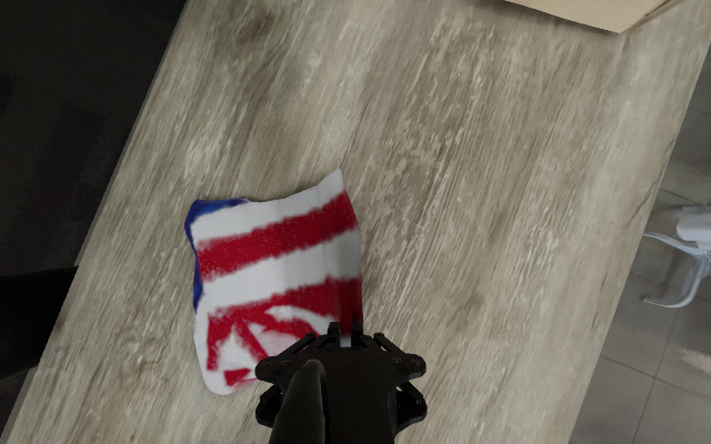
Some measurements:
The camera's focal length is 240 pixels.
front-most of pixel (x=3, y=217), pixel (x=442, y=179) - Pixel (x=442, y=179)
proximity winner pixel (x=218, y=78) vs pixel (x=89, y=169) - Pixel (x=218, y=78)
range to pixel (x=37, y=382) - 11.0 in
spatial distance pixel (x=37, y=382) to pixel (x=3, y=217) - 64.3 in
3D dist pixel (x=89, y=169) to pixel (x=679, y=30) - 75.5 in
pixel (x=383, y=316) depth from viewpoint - 11.0 in
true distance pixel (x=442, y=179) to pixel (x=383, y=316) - 7.0 in
